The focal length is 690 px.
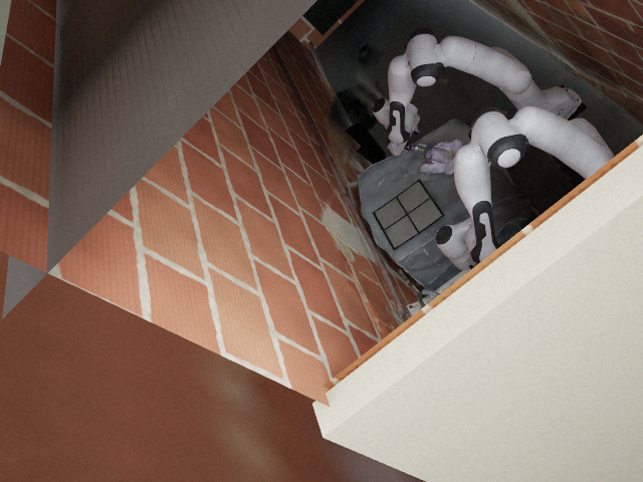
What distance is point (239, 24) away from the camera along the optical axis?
1.187 meters

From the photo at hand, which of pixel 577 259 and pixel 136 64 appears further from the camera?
pixel 577 259

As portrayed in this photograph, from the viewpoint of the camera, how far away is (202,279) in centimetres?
167.7

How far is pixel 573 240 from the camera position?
1508mm

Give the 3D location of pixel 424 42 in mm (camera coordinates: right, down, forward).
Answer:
(364, -701, 2436)

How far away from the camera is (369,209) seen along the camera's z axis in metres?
3.097

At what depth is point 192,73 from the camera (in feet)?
4.012

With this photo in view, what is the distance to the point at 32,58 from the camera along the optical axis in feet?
5.817

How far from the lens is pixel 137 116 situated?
1.298 meters

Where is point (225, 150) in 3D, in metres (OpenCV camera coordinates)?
(-0.344, -0.326, 2.468)

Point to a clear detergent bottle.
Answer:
[429, 152]

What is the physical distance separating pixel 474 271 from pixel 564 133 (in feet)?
2.092

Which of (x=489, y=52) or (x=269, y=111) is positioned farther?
(x=269, y=111)

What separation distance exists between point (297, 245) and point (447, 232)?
51.0 centimetres

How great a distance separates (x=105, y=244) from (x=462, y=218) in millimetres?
1731

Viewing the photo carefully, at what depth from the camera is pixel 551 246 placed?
1.538 m

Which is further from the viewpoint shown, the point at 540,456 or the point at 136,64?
the point at 540,456

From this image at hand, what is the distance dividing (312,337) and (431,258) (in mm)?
1090
